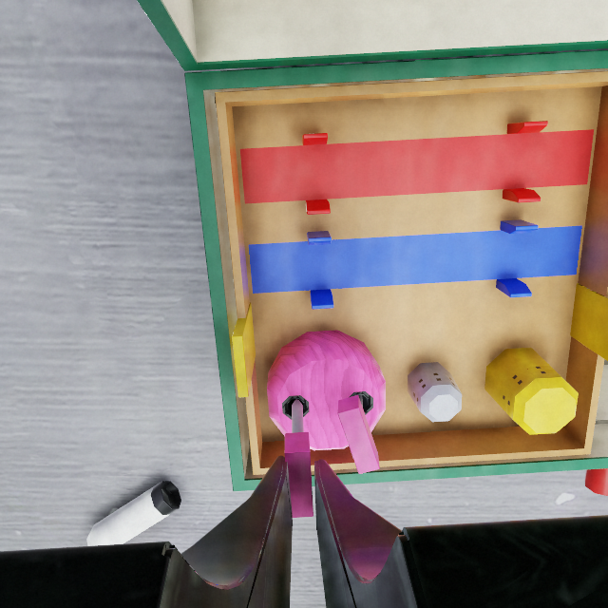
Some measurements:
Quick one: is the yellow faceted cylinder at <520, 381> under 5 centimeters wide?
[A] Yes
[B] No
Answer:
A
